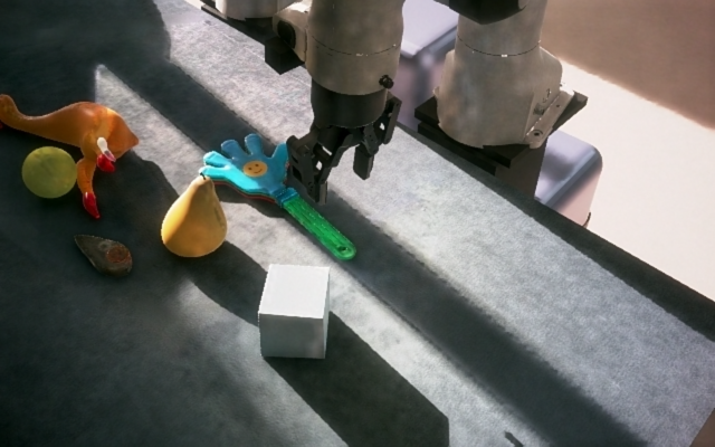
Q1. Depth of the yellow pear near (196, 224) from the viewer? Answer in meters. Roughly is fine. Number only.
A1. 0.89

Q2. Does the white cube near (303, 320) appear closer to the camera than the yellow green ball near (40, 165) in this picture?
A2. Yes.

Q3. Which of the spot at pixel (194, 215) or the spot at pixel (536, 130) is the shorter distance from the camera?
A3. spot at pixel (194, 215)

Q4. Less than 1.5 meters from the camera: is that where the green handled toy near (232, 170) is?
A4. Yes.

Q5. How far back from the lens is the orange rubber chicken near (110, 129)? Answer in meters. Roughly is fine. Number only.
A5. 1.01

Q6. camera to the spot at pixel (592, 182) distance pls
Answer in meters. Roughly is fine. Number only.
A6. 1.62

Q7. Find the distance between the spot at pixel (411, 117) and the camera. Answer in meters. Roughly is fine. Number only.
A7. 1.31

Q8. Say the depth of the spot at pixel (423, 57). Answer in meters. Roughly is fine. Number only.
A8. 1.23

